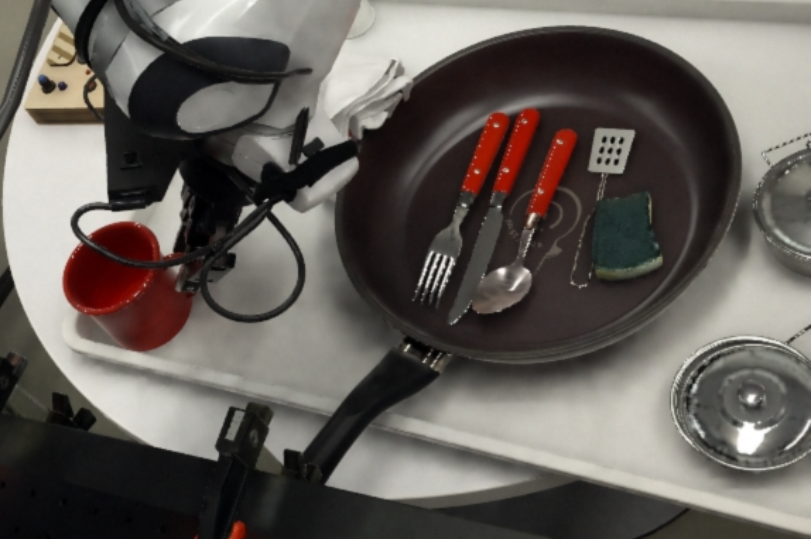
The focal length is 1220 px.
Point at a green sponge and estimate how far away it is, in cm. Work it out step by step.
Position in the image: (613, 244)
Endpoints: (592, 243), (652, 232)
Size in the image = sqrt((652 - 592)**2 + (243 - 232)**2) = 61 px
True size ~ 4.5 cm
Depth = focal length * true size / size in the image = 1220 * 4.5 / 61 = 90.0 cm
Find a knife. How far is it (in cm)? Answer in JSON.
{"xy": [488, 246], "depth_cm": 97.9}
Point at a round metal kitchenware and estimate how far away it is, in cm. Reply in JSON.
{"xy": [739, 340], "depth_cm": 84.1}
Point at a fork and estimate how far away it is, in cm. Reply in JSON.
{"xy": [476, 174], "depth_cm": 101.0}
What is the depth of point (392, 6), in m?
1.178
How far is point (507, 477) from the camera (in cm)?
88.2
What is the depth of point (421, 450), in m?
0.919
